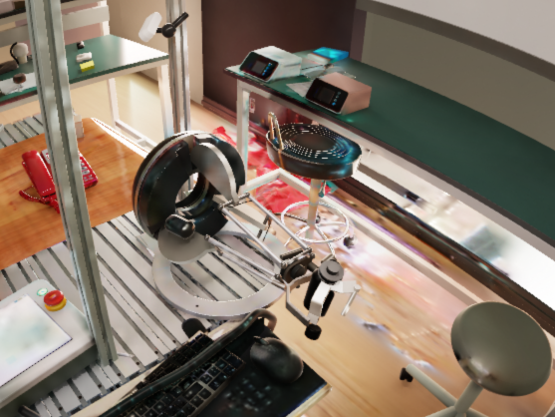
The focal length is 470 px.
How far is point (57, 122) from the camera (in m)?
0.50
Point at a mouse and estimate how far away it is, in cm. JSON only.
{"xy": [280, 369], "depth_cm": 74.5}
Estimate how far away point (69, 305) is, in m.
0.83
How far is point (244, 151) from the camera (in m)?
2.16
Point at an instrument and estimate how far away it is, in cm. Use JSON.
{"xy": [280, 69], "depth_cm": 178.8}
